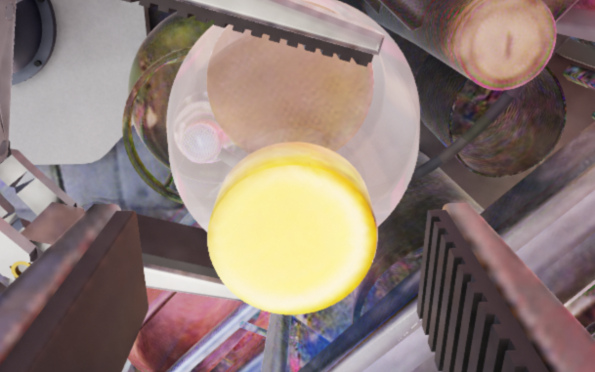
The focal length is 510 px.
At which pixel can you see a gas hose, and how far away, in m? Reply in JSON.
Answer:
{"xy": [424, 170], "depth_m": 0.601}

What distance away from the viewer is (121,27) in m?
0.802

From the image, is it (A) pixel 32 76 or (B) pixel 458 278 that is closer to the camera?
(B) pixel 458 278

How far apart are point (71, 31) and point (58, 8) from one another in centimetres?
3.9

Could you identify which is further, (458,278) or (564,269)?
(564,269)

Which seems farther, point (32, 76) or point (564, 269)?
point (32, 76)

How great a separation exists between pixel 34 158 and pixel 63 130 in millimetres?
78

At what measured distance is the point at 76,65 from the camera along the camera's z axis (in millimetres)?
824

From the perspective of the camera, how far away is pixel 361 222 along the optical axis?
3.60 inches

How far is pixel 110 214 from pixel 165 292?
0.574 metres

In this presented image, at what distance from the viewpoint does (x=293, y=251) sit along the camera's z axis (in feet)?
0.308

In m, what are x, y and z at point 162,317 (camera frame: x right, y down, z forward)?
(-0.199, 0.194, 0.748)

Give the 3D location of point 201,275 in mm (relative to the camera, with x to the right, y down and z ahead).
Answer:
(-26, 24, 138)

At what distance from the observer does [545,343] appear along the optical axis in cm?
5.3

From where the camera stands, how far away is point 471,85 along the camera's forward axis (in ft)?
2.882

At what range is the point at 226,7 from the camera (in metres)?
0.110

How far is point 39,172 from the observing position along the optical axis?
15.2cm

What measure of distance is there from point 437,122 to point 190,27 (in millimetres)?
379
